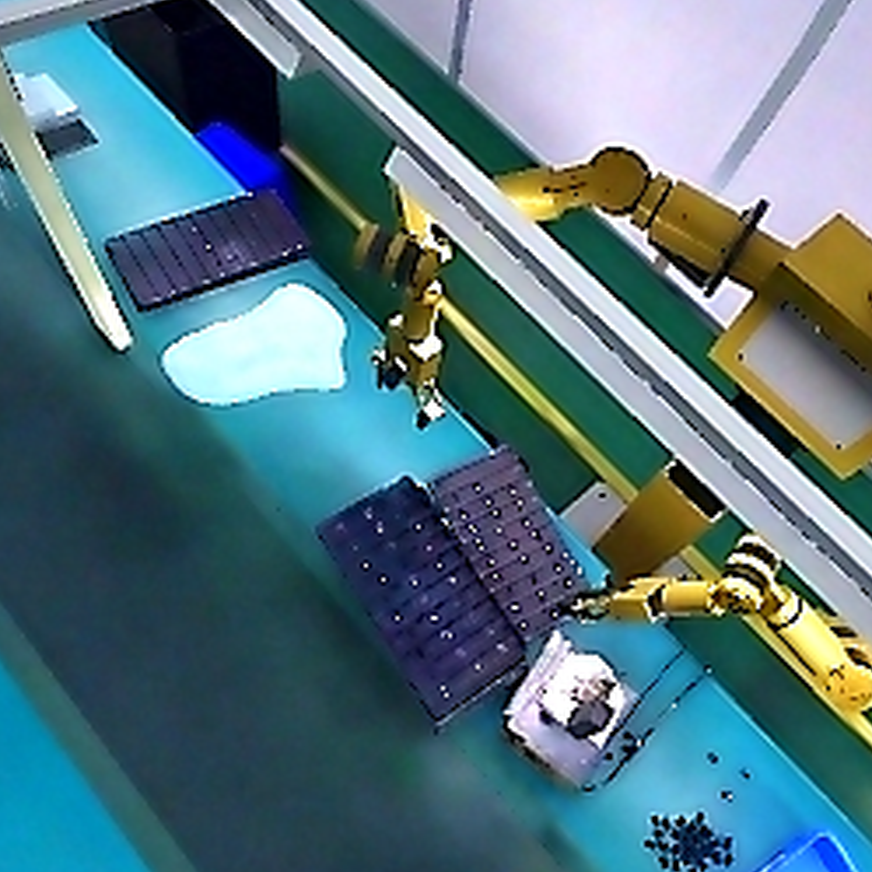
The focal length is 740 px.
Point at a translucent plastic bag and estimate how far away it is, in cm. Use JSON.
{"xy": [253, 355], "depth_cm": 147.1}
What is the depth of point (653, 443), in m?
2.52
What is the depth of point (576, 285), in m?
0.95
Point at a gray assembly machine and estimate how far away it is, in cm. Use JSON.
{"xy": [541, 726], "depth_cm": 122.8}
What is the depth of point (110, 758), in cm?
114.0
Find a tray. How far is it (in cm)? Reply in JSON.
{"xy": [159, 264], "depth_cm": 152.8}
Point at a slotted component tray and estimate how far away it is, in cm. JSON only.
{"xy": [499, 474], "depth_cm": 149.8}
